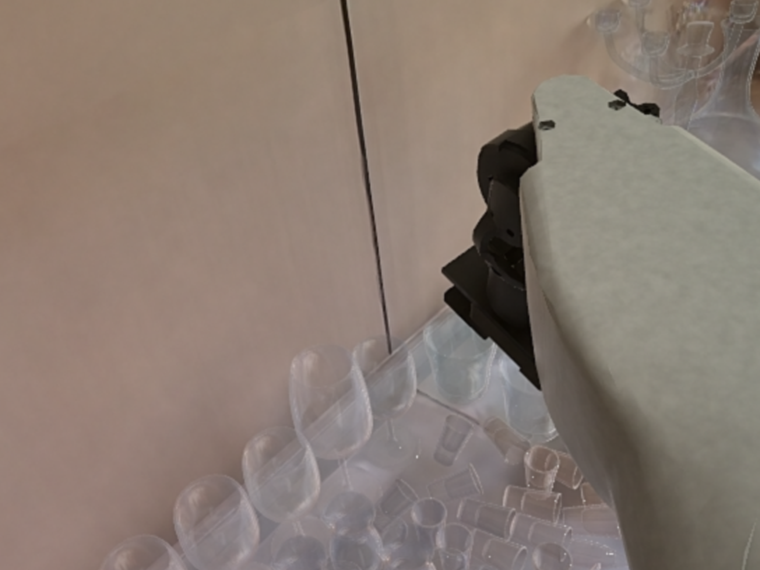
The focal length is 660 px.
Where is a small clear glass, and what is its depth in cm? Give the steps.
Pixel: (458, 435)
Edges: (436, 462), (464, 417)
Size in the image = √((464 - 436)² + (462 - 417)²) = 53 px
Physical size ≈ 5.8 cm
Depth = focal length · physical size / size in the image = 660 · 5.8 / 53 = 72.2 cm
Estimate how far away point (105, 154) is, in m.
0.460
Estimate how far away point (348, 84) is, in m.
0.609
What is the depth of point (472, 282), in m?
0.441
